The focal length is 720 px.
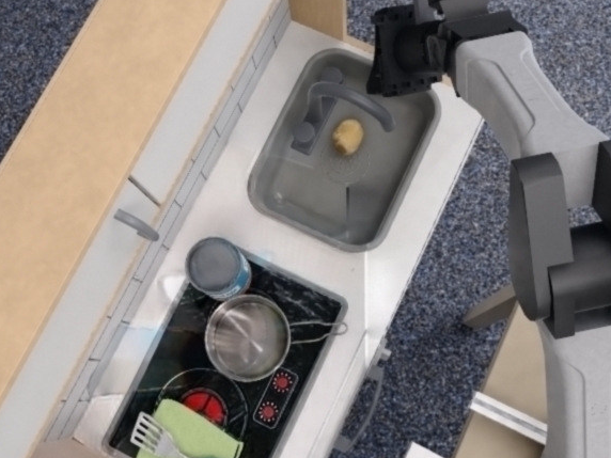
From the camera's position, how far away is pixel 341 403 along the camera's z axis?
85.3 centimetres

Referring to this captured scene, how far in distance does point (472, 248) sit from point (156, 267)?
73.3 centimetres

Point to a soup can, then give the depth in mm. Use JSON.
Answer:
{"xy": [216, 269], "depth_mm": 808}

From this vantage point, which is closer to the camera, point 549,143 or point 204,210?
point 549,143

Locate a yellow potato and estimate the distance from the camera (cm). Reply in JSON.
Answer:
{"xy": [347, 143], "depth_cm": 94.5}

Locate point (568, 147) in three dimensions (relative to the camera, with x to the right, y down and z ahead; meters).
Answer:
(0.185, -0.057, 0.505)

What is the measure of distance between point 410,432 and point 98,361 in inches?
27.74

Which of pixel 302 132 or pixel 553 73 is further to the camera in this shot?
pixel 553 73

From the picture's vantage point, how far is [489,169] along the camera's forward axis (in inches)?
56.87

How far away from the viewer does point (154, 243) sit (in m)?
0.842

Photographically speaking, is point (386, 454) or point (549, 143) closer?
point (549, 143)

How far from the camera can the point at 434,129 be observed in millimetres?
910

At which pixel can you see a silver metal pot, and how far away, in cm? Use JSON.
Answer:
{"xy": [247, 345], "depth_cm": 86.7}

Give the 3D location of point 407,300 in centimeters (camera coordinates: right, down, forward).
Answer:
(19.7, 13.8, 140.0)

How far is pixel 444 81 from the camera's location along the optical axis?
0.928 metres

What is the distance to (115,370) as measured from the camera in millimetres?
876

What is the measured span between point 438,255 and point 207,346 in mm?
689

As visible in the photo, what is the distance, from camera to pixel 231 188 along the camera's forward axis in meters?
0.915

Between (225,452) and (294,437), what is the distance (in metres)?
0.080

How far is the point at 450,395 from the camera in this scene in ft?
4.459
